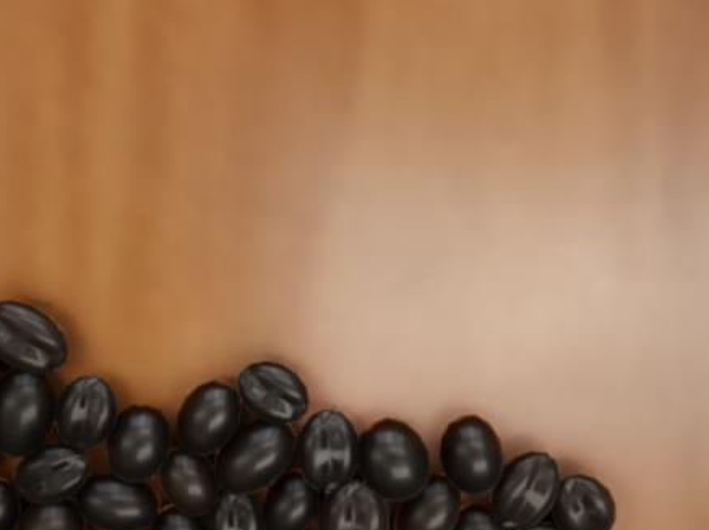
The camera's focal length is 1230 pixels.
Estimate depth: the point at [524, 256]. Answer in a sentence.
=> The depth is 137 millimeters.
The point at [635, 240] — depth? Answer in a sentence.
=> I'd estimate 137 millimeters.
How long would a straight line from the point at [292, 410] to the point at [524, 256] be? Answer in a sentence.
=> The distance is about 31 millimeters.
